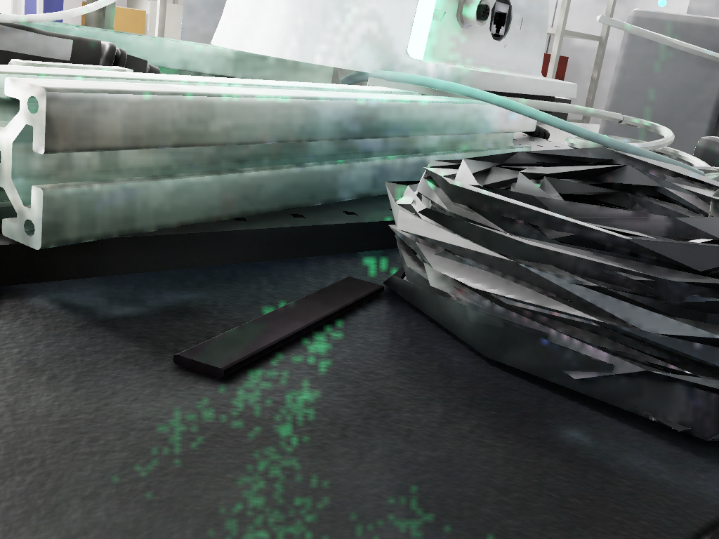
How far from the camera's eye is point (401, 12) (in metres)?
0.387

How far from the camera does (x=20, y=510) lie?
0.121 m

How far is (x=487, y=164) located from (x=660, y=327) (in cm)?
9.5

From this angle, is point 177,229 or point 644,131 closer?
point 177,229

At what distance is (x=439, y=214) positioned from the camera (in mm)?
214

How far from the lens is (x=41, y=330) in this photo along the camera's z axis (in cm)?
18.4

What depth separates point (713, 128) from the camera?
579 mm

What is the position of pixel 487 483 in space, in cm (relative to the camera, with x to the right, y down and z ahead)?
(2.4, 4.0, 15.2)

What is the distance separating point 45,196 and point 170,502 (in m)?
0.098

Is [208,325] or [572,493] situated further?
[208,325]

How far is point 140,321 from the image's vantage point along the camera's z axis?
0.199 metres

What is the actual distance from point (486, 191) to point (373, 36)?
0.648 feet

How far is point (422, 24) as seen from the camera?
1.271ft

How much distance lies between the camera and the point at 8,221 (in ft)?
0.673

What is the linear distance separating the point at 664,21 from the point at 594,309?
1.578 feet

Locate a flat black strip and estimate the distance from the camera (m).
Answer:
(318,311), 0.218 m

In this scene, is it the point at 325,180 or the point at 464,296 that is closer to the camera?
the point at 464,296

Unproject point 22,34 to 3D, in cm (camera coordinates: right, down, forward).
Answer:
(-15.4, -10.7, 37.2)
